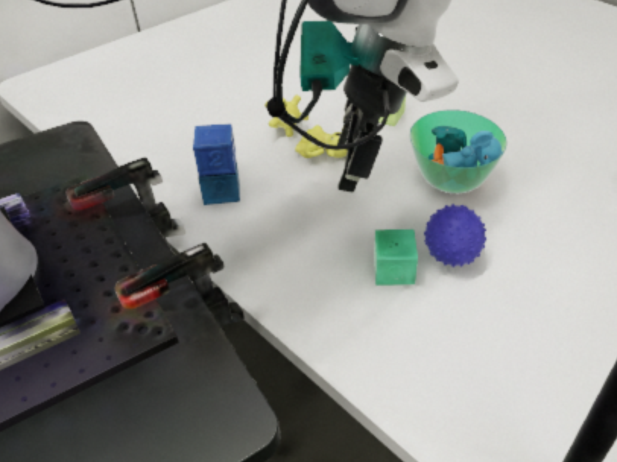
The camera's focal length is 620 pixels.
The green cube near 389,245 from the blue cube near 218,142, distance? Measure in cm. 29.2
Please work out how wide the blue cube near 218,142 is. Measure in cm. 5.8
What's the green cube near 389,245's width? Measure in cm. 5.6
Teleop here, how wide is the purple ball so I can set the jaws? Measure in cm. 7.9
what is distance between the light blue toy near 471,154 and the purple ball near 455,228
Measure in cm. 13.9
